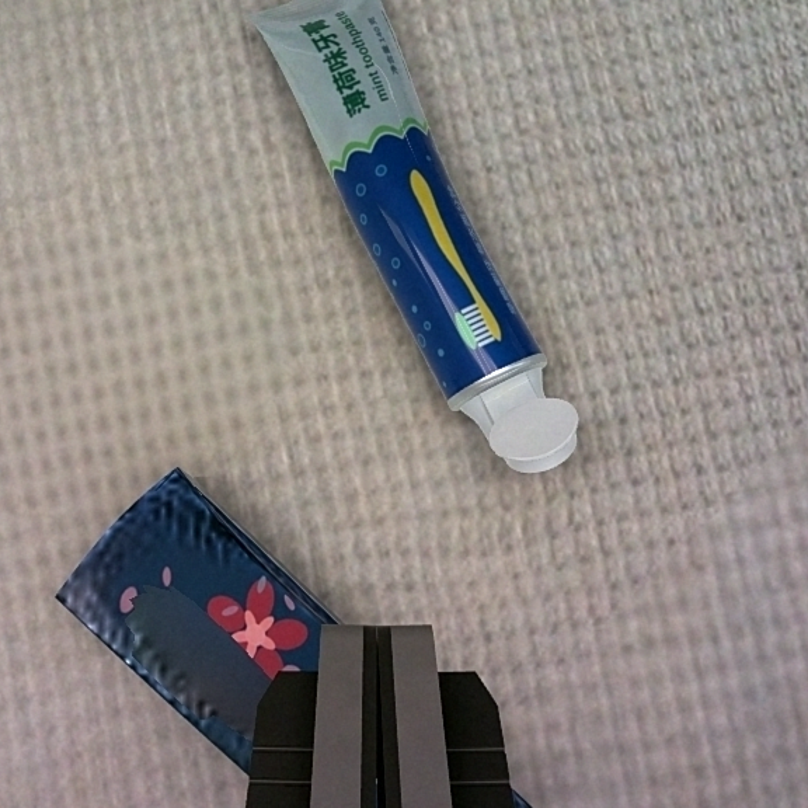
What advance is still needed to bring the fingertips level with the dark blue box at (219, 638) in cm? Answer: 14.7
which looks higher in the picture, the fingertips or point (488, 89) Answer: Point (488, 89).
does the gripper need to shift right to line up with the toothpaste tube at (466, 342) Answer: Yes.
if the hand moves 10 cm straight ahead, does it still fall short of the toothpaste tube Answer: Yes.
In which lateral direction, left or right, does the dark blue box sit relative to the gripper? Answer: left
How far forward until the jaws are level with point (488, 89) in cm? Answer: 31.3
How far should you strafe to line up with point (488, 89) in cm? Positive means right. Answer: 5.0
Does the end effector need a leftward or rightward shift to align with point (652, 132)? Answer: right
